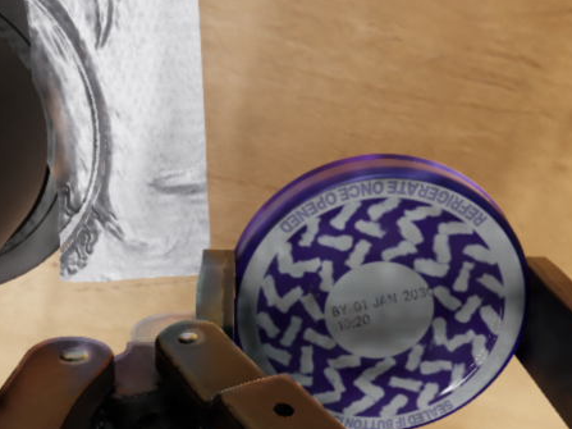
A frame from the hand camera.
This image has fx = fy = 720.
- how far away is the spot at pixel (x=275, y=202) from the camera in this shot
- 15.3 centimetres
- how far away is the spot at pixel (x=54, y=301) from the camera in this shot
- 23.0 centimetres
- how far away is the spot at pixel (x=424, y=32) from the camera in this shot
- 21.0 centimetres
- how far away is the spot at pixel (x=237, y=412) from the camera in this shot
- 9.5 centimetres
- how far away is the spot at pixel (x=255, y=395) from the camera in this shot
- 9.9 centimetres
